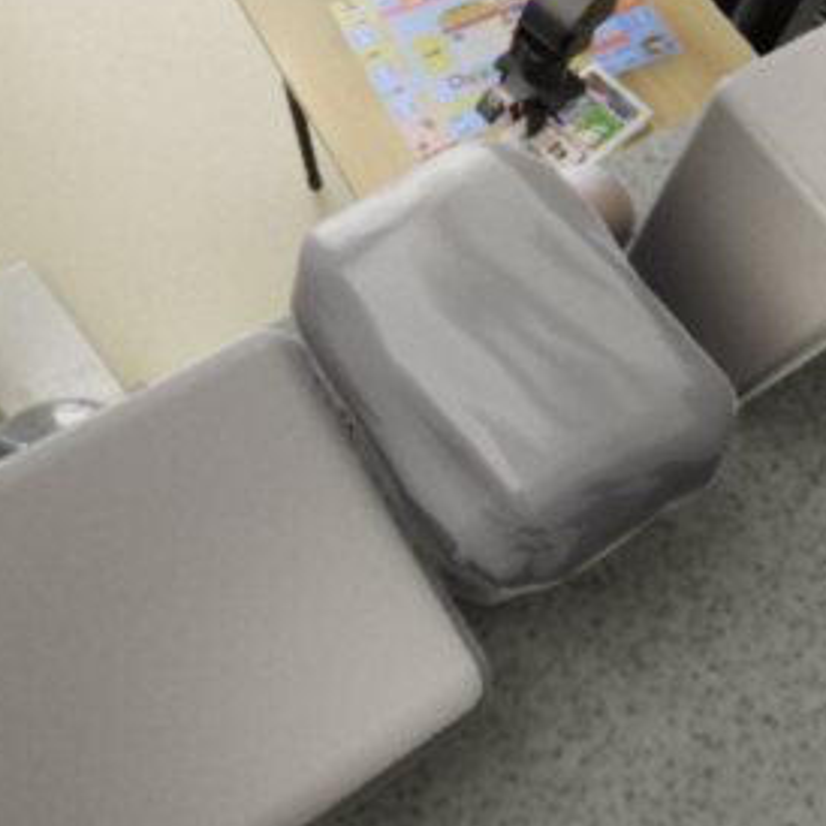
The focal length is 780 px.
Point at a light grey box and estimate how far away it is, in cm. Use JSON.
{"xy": [116, 580], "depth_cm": 31.8}
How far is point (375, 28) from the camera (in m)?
1.095
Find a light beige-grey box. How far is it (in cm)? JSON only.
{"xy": [806, 140], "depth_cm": 31.1}
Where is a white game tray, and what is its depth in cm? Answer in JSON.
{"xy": [637, 110], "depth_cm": 104.8}
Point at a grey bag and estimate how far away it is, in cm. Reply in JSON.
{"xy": [565, 453], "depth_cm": 31.4}
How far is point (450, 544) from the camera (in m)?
0.319
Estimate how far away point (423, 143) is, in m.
1.032
